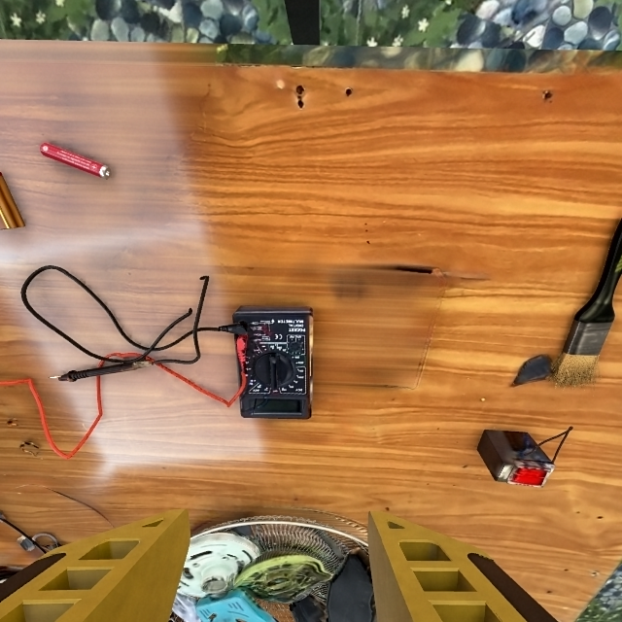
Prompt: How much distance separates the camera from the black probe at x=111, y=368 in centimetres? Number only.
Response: 32.2

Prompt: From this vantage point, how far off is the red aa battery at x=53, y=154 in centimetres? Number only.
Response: 23.9

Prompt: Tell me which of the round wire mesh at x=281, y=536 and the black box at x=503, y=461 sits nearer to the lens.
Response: black box

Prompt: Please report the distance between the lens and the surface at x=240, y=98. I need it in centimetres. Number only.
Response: 23.1

